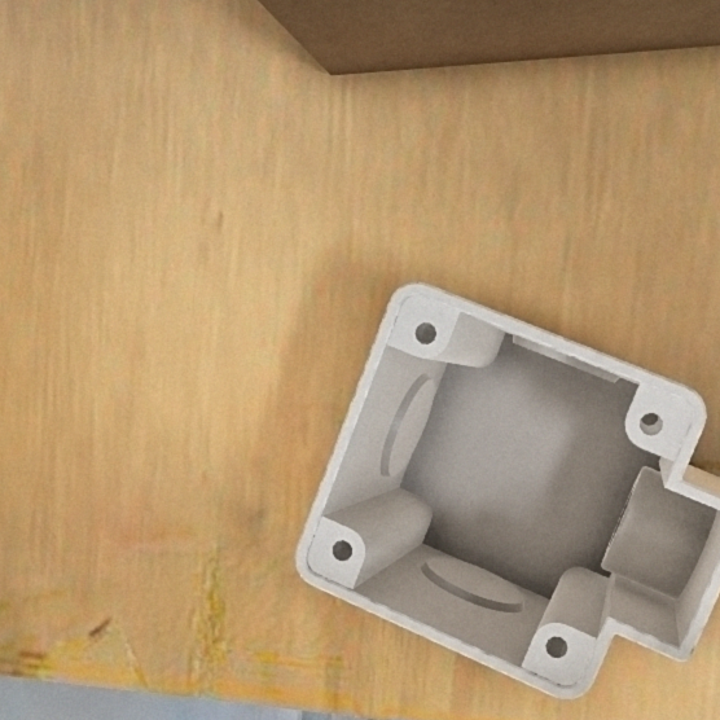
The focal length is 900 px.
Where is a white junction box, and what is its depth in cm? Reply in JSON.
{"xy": [505, 435], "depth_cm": 20.0}
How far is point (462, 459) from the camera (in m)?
0.203
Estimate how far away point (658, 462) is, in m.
0.194
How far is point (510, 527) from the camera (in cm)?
20.1
